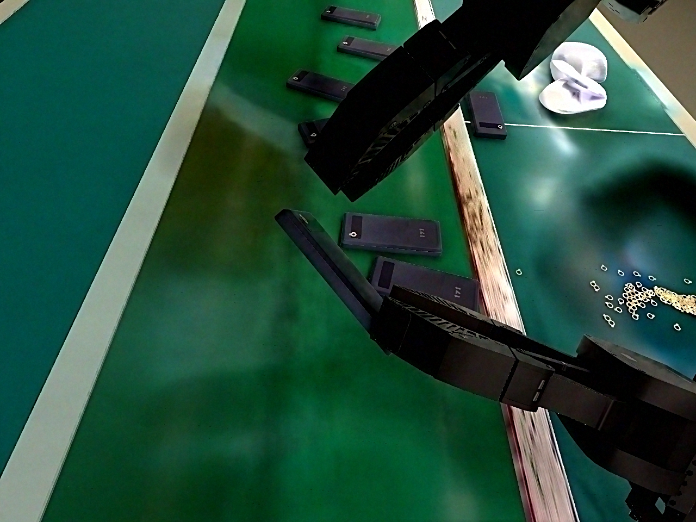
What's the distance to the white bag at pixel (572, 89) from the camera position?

601 mm.

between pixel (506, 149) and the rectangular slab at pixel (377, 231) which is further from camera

Pixel (506, 149).

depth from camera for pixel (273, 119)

561 mm.

